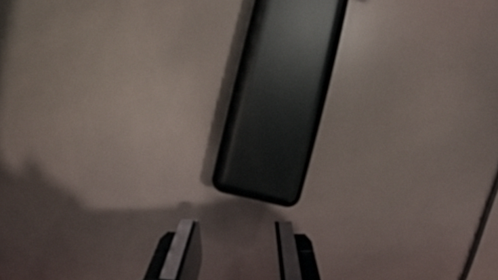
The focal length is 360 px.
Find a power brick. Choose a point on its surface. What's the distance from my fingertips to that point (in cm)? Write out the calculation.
Where the fingertips would meet: at (235, 249), depth ≈ 13.3 cm
Power brick: at (252, 137), depth ≈ 14.5 cm
Ahead = object depth - fingertip depth = 14.5 - 13.3 = 1.2 cm
Right of the fingertips ≈ 0.6 cm
Down from the fingertips ≈ -4.3 cm
Distance = sqrt(ahead^2 + right^2 + down^2) = sqrt(1.2^2 + 0.6^2 + (-4.3)^2) = 4.5 cm
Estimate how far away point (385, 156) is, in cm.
23.8
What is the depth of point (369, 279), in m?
0.24
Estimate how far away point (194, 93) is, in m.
0.23
